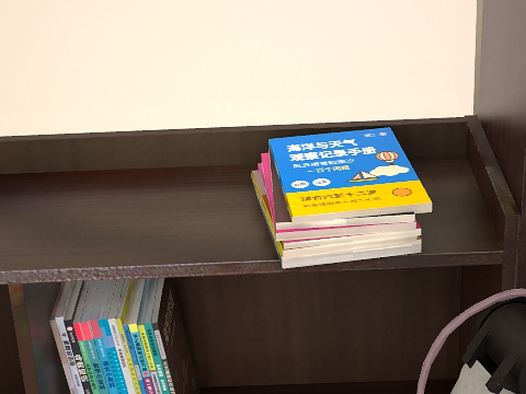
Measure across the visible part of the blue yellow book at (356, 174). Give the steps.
Physical size ≈ 16.6 cm
Endpoints: (280, 182), (412, 169)
Apparent size = √((412 − 280)² + (182 − 169)²) = 133 px
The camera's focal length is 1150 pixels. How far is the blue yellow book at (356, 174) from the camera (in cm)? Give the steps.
Depth = focal length × physical size ÷ apparent size = 1150 × 16.6 ÷ 133 = 143.5 cm
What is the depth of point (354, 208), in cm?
134.0
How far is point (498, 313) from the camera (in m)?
1.11
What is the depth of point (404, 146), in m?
1.61
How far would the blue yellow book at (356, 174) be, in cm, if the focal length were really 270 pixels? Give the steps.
Depth = focal length × physical size ÷ apparent size = 270 × 16.6 ÷ 133 = 33.7 cm
